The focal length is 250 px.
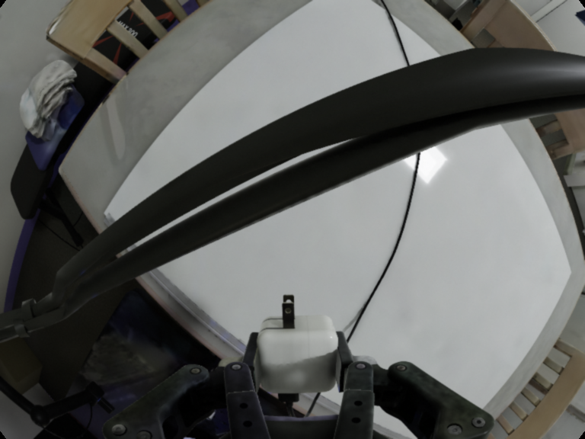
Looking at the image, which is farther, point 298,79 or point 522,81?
point 298,79

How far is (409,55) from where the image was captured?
32.3 centimetres

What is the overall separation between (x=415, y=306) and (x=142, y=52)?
698 millimetres

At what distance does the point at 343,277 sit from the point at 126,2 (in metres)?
0.614

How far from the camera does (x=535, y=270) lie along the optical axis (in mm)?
347

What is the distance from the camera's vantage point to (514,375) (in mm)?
364

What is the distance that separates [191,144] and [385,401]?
1.145ft

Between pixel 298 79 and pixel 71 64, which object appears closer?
pixel 298 79

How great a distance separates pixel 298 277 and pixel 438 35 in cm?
51.1

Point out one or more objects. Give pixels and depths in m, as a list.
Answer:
- white towel (50, 89): 0.495 m
- chair (99, 14): 0.233 m
- phone charger (289, 363): 0.121 m

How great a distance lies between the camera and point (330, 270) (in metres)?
0.330

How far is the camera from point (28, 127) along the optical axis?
481 millimetres

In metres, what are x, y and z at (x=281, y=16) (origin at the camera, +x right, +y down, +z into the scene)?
(-0.018, -0.340, 0.319)

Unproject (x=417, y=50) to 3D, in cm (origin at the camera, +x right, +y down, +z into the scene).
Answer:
(21.5, -29.1, 32.3)

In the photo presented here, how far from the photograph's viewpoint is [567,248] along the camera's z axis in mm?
356

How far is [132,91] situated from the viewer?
1.038 feet

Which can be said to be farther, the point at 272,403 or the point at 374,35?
the point at 272,403

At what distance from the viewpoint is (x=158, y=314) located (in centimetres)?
35.7
